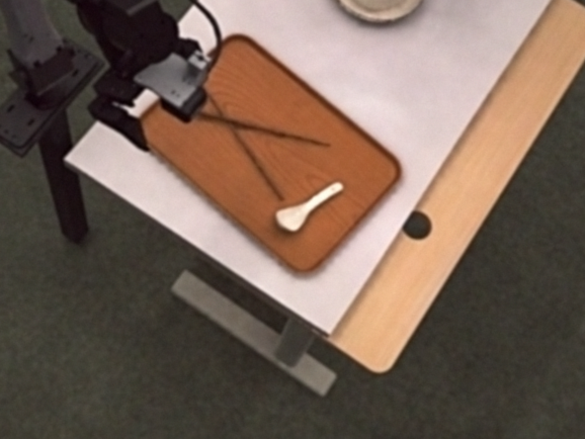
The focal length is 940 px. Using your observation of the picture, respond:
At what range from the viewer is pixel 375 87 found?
5.161 ft

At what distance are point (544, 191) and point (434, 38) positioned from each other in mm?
783

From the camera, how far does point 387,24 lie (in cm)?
162.3

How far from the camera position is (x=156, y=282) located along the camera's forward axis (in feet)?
6.716

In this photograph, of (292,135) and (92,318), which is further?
(92,318)

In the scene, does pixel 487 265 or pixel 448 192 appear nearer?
pixel 448 192

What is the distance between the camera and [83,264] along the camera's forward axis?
2037 mm

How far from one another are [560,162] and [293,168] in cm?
104.6

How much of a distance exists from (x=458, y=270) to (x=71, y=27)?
1.089m

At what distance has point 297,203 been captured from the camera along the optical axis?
1.475m

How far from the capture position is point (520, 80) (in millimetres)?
1645

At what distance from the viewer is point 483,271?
2172 mm

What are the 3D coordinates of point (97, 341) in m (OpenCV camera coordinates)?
(-0.415, 0.260, 1.979)

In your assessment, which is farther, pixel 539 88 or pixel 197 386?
pixel 197 386

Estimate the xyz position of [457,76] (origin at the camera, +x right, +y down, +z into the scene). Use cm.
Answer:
(28.0, -24.3, 160.3)

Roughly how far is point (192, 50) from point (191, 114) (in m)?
0.100

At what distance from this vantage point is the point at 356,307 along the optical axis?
1452 millimetres
